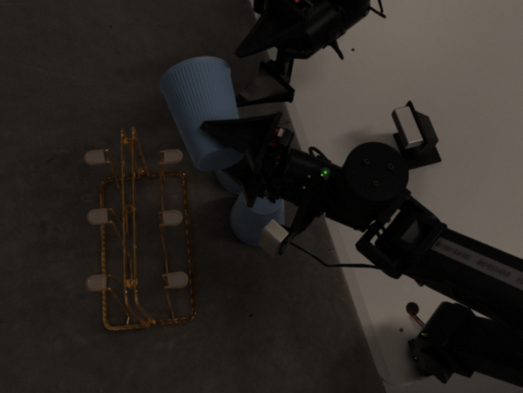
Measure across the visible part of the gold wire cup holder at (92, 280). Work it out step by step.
Physical size ≈ 25.4 cm
Edge pixels: (129, 137), (143, 327)
Apparent size = √((143 − 129)² + (327 − 137)²) = 191 px
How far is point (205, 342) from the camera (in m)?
0.82
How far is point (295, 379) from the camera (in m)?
0.81
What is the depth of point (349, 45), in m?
1.01
